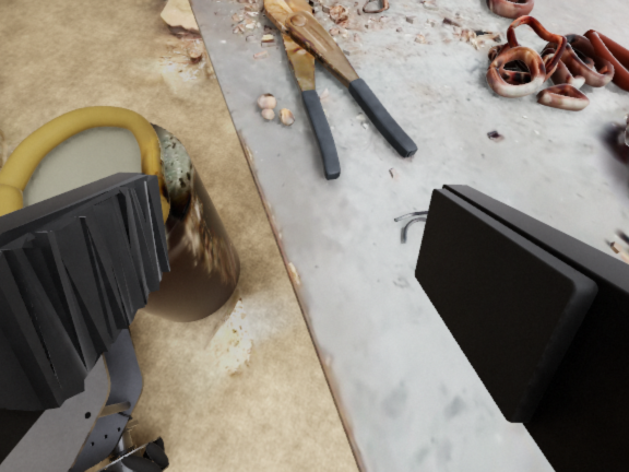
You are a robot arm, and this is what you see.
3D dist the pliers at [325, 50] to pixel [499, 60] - 0.145 m.
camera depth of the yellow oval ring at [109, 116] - 0.586 m.
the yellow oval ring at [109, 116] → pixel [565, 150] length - 0.717 m.
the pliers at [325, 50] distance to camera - 0.251 m.
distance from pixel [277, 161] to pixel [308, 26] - 0.134 m.
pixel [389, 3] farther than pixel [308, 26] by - 0.043 m.
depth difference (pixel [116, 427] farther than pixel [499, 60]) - 0.486 m.
